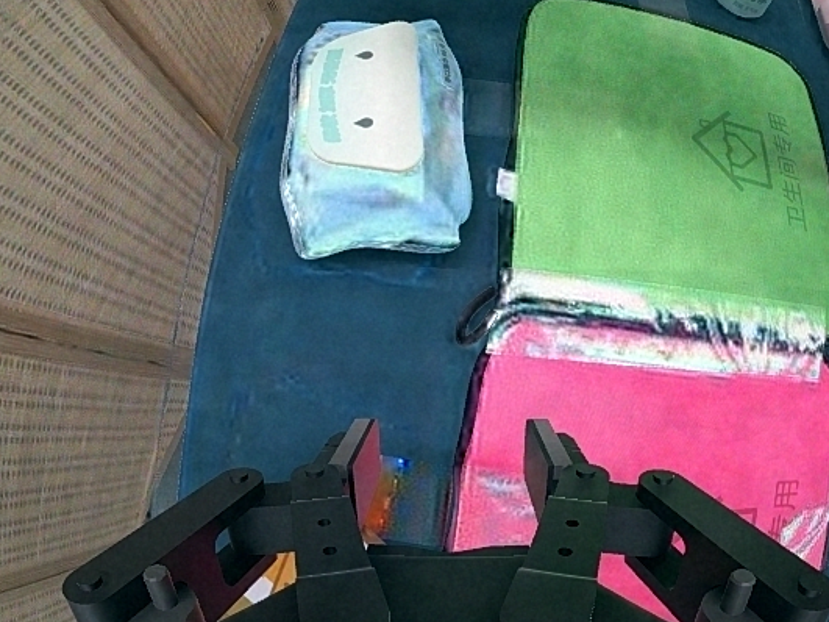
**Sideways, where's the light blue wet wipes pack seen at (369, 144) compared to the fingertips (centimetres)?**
Something like 5.0 centimetres to the left.

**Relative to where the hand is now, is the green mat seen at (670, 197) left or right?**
Hmm, right.

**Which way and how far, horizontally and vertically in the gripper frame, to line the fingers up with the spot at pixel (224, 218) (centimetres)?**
To line the gripper up with the spot at pixel (224, 218) in its own frame, it should move 17.2 centimetres to the left and 8.9 centimetres up.

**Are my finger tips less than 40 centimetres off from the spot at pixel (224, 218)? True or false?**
True.

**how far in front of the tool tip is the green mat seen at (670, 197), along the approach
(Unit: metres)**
Roughly 0.183 metres ahead of the tips.

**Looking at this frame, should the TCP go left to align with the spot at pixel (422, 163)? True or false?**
True.

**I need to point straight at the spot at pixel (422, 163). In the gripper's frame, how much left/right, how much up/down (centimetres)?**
To line the gripper up with the spot at pixel (422, 163) in its own frame, it should move 1.9 centimetres to the left and 11.4 centimetres up.

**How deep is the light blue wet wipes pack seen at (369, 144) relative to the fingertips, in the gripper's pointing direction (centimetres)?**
The light blue wet wipes pack seen at (369, 144) is 13.6 centimetres ahead.

